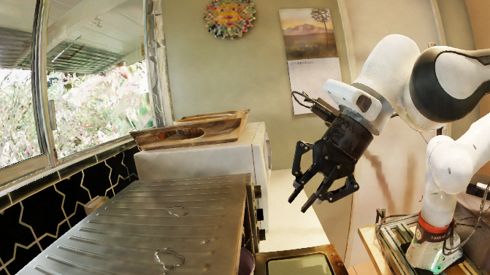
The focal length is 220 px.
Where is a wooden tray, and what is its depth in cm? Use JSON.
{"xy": [168, 133], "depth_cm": 85.5}
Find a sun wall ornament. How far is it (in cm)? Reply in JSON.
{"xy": [223, 14], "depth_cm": 104.0}
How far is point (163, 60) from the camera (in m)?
1.15
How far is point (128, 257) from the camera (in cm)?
21.2
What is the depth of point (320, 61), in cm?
109.4
